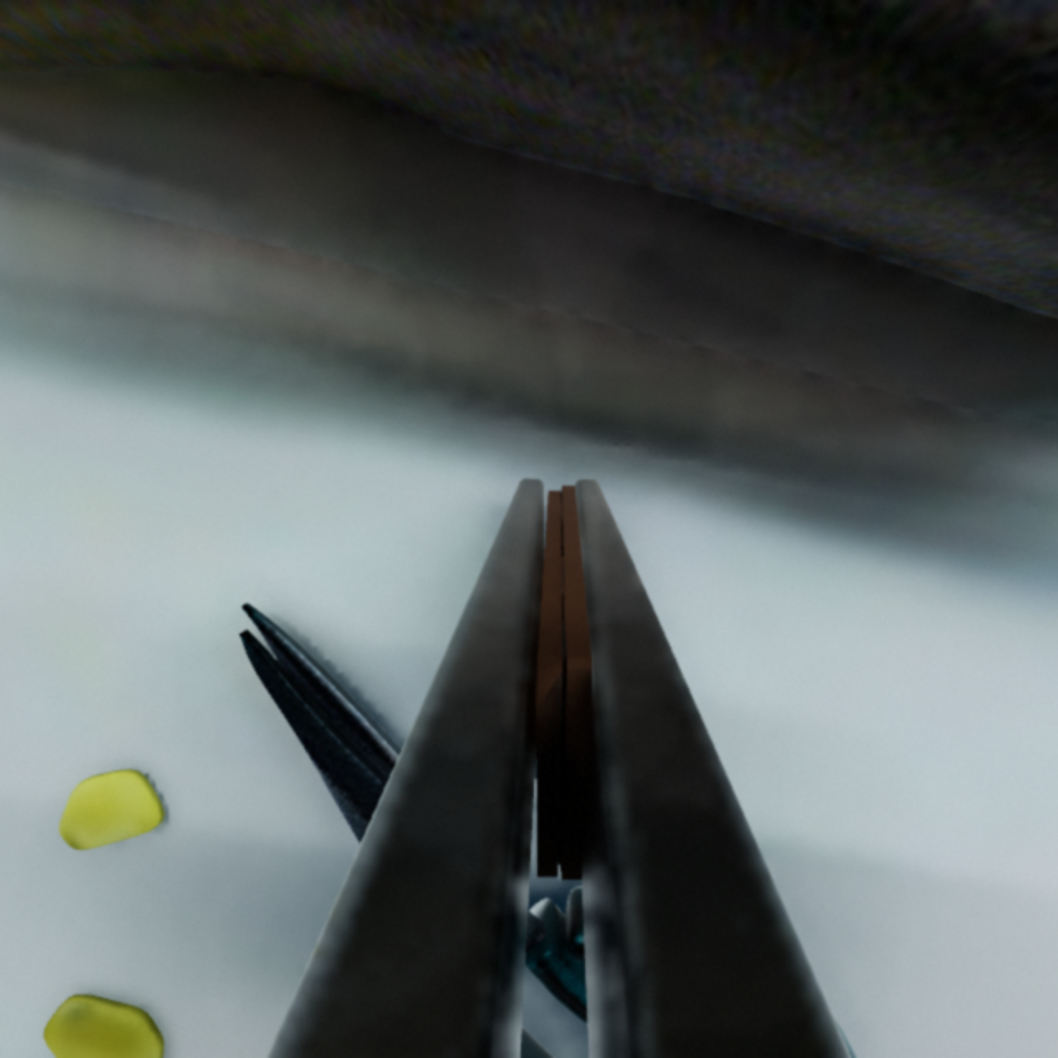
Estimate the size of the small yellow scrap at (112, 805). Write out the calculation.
Real size ~ 2.0 cm
Edges: (59, 822), (156, 793)
Apparent size = sqrt((156 - 59)**2 + (822 - 793)**2) = 101 px
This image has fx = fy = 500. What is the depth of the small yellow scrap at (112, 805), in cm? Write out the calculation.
Distance = focal length * real size / apparent size = 500 * 2.0 / 101 = 9.9 cm
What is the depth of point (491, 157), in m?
0.086
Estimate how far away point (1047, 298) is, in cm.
8.0
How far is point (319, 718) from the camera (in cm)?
9.1
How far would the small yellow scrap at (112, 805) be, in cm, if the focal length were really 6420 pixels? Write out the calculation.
Distance = focal length * real size / apparent size = 6420 * 2.0 / 101 = 127.1 cm
